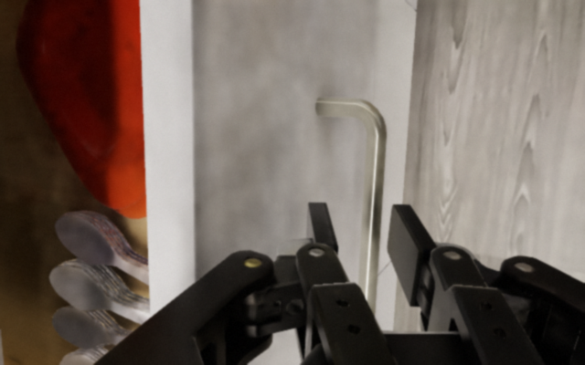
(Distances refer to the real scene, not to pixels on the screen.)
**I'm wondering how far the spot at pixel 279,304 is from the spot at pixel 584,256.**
The distance is about 846 mm.

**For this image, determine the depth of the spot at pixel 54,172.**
Its depth is about 314 mm.

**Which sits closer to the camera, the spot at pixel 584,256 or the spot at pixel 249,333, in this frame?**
the spot at pixel 249,333

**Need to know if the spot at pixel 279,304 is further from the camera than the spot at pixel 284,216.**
No.

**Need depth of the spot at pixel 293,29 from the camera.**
Roughly 161 mm from the viewpoint.

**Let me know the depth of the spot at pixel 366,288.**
185 mm or so.

